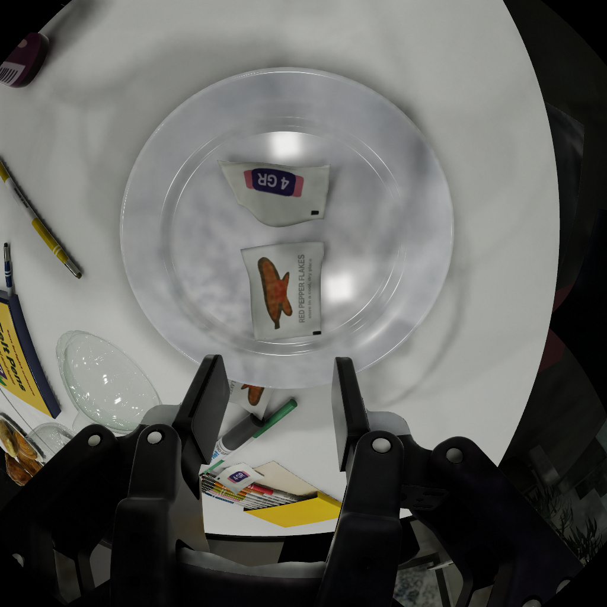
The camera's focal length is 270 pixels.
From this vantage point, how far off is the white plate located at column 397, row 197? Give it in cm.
Maybe 12.3 cm.
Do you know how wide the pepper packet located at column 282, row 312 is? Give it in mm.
40 mm, roughly.
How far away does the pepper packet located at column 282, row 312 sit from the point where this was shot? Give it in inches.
6.0 in from the camera.
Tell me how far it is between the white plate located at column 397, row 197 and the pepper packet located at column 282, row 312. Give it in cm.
About 9.0 cm apart.
